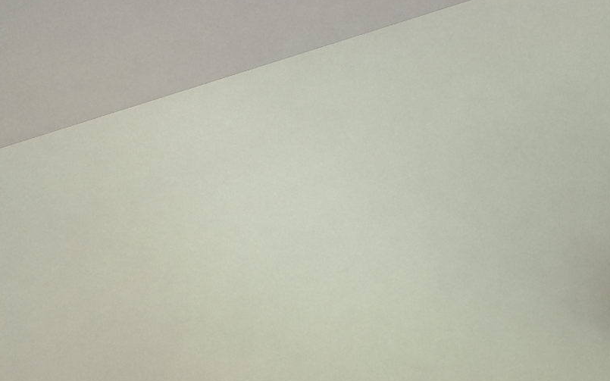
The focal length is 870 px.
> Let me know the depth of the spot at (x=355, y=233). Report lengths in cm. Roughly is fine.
22 cm
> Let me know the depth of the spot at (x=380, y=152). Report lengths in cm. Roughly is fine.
25 cm
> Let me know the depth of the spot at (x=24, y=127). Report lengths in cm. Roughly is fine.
27 cm
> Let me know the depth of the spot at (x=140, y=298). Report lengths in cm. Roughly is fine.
20 cm
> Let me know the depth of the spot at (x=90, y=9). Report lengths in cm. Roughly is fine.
34 cm
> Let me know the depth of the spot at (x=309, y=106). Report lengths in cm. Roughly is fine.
27 cm
